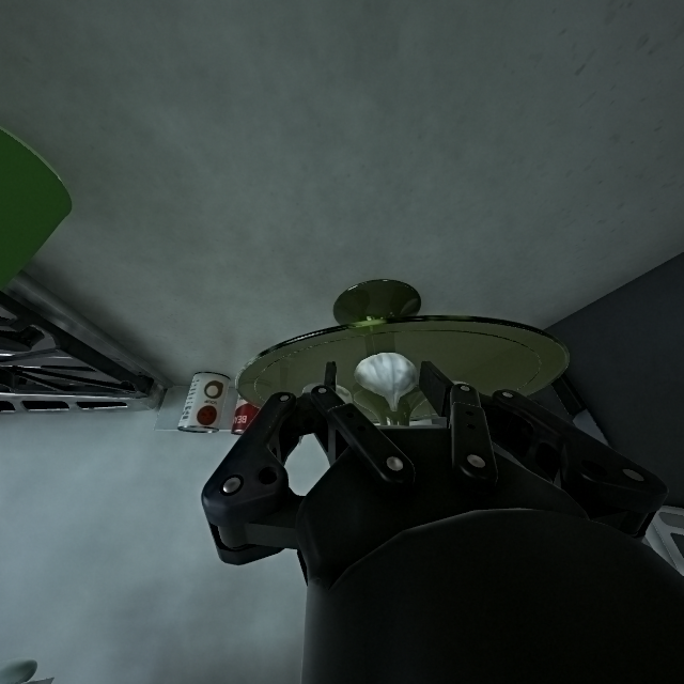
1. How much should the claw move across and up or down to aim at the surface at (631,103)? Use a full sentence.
The planar move that aligns the end effector with the surface at (631,103) is 14.6 centimetres right and 16.6 centimetres up.
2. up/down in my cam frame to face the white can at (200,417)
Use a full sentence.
In the wrist camera frame, the gripper points at the white can at (200,417) by going down.
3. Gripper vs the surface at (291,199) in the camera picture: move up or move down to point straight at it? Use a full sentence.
In the gripper's camera frame, the direction toward the surface at (291,199) is up.
